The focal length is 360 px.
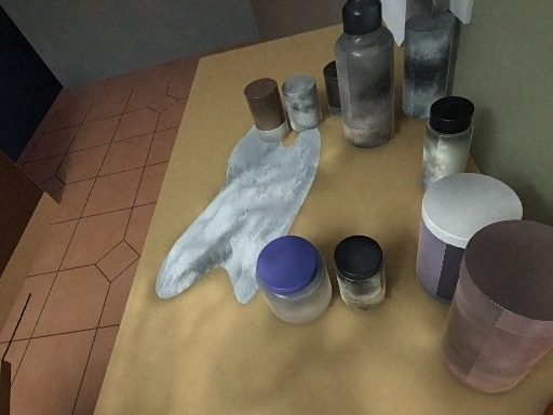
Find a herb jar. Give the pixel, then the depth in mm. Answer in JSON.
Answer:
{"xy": [454, 139], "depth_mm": 428}

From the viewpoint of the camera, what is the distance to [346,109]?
22.31 inches

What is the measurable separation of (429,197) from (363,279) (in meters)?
0.106

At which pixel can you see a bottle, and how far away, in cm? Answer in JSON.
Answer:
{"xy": [364, 97], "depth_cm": 52.9}

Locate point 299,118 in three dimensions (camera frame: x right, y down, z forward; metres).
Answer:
(0.042, -0.161, 0.650)

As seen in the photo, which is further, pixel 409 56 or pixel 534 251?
pixel 409 56

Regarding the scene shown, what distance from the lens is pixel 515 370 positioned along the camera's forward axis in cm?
29.2

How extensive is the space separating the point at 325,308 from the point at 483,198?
0.215m

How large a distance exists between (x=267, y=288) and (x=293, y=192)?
207 millimetres

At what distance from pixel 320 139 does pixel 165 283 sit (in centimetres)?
35.7

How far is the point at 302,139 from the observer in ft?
2.079

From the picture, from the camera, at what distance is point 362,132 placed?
0.579m

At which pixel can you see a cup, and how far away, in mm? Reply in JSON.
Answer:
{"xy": [493, 293], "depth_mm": 235}

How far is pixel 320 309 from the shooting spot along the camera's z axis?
0.429 meters

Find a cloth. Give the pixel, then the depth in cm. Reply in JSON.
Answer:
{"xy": [239, 239], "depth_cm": 52.9}

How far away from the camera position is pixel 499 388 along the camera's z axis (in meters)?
0.334

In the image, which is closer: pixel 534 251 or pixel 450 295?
pixel 534 251

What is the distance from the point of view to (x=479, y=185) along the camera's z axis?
1.130 feet

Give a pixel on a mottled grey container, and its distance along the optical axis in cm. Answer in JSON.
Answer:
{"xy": [305, 114], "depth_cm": 64.1}

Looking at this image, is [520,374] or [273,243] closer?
[520,374]

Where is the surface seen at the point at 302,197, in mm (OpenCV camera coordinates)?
(42, -16, 567)

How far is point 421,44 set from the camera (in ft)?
1.719
